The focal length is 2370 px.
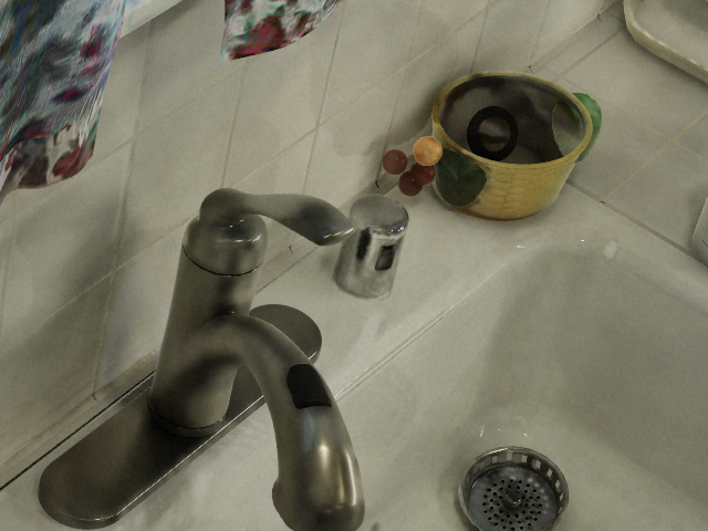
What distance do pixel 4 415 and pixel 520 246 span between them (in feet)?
1.565

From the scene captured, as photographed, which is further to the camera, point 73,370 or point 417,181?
point 417,181

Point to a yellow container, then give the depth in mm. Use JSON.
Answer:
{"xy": [514, 125], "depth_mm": 1800}

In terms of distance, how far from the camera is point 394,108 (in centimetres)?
176.9

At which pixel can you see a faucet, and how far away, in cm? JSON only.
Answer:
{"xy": [315, 496], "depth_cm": 131.3}

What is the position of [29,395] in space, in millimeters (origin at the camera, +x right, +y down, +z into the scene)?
(-207, 83, 1511)

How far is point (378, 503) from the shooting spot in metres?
1.816

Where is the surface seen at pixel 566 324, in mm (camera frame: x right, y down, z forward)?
(167, 47, 1866)

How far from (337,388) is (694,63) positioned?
1.711 feet

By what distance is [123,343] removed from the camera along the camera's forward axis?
1587 mm

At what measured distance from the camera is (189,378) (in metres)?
1.531

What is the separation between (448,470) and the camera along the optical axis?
6.164 feet

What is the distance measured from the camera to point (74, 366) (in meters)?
1.544

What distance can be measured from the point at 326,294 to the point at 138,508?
260mm

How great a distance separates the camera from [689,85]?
78.54 inches

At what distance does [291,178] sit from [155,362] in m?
0.164

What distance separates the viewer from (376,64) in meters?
1.696

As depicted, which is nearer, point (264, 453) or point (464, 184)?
point (264, 453)

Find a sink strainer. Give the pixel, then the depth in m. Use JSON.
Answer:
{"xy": [523, 488], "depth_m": 1.867}

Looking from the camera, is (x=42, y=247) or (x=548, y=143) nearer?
(x=42, y=247)
